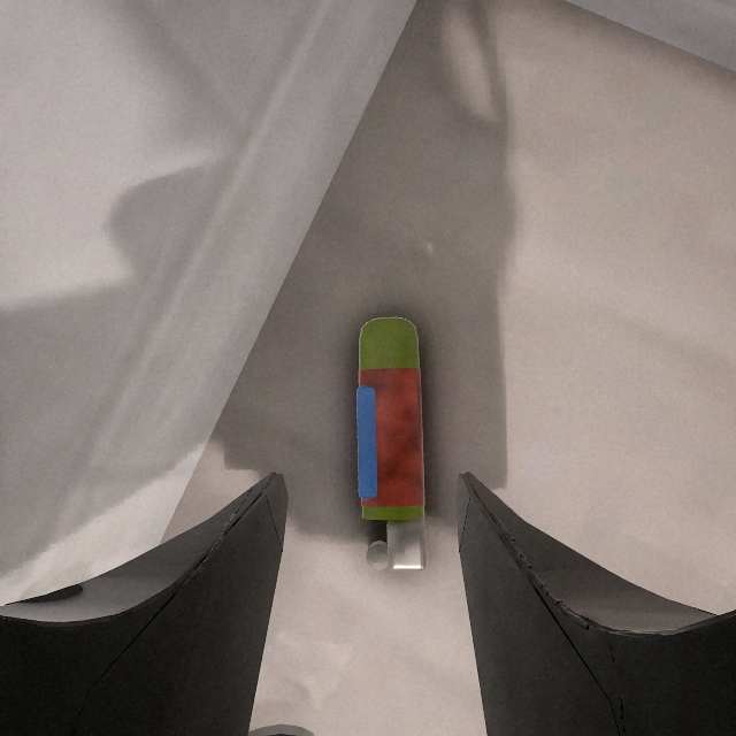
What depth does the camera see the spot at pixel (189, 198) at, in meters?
0.144

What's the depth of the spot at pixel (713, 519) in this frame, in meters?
0.187

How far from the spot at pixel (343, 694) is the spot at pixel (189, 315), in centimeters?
13.0

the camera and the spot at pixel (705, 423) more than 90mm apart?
yes

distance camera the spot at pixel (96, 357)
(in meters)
0.137

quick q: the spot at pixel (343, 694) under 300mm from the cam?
yes

